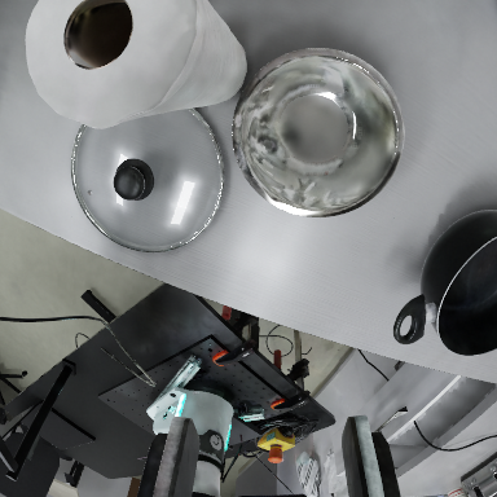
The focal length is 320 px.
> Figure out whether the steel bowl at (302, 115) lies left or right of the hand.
Right for the steel bowl at (302, 115).
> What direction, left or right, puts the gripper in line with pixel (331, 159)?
Right, no doubt.
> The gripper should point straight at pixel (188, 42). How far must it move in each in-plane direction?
3.8 cm to the left and 13.7 cm up in the gripper's frame.
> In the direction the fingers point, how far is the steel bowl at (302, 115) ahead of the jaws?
About 36.5 cm.
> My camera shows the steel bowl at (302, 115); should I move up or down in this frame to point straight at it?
Up, toward the steel bowl at (302, 115).
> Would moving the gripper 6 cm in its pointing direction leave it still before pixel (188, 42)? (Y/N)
Y
